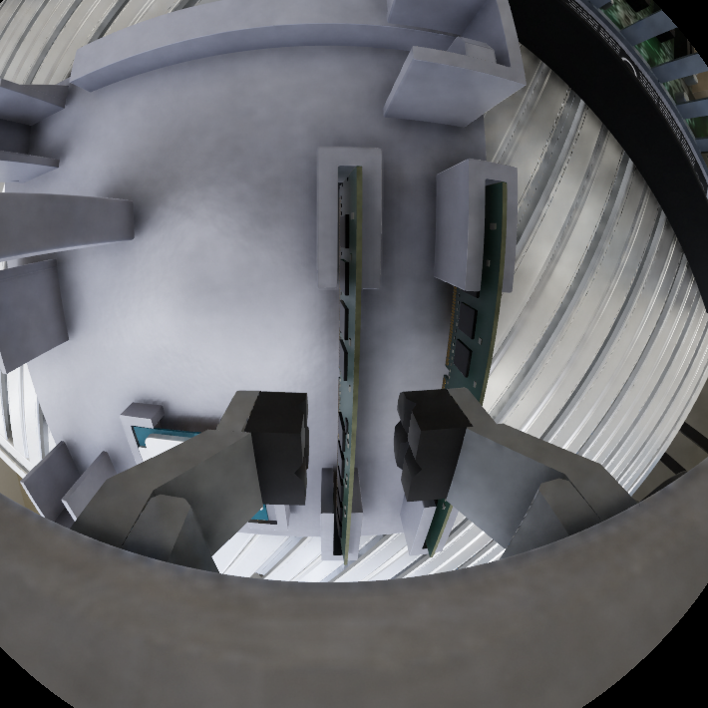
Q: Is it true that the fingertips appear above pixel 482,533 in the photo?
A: yes
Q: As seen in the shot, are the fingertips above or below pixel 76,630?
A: above
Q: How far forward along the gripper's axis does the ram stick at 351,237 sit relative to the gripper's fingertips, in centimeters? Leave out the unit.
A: 1.5
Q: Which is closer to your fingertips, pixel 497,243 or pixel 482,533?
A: pixel 497,243
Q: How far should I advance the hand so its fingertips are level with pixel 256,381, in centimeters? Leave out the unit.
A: 3.9
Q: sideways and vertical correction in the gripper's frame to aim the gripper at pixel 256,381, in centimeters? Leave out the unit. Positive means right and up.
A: [-3.1, -1.1]
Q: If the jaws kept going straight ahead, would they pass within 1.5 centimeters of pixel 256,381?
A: no
